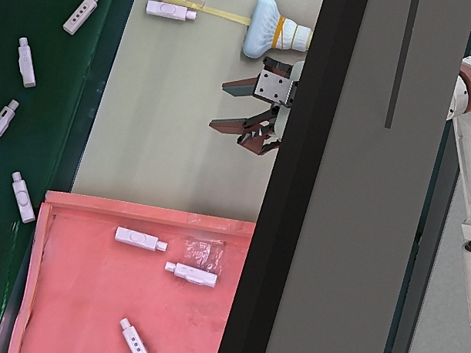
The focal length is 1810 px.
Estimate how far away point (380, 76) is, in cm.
117.4
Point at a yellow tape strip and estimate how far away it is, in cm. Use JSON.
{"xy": [231, 16], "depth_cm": 205.3}
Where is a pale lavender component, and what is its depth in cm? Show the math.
Pixel: (167, 11)
Edges: (147, 6), (196, 15)
Apparent size = √((196 − 147)² + (15 − 6)²) = 50 px
Physical size ≈ 5.7 cm
Distance from the camera = focal length × physical size ÷ apparent size = 1810 × 5.7 ÷ 50 = 206.3 cm
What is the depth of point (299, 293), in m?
1.130
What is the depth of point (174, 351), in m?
1.920
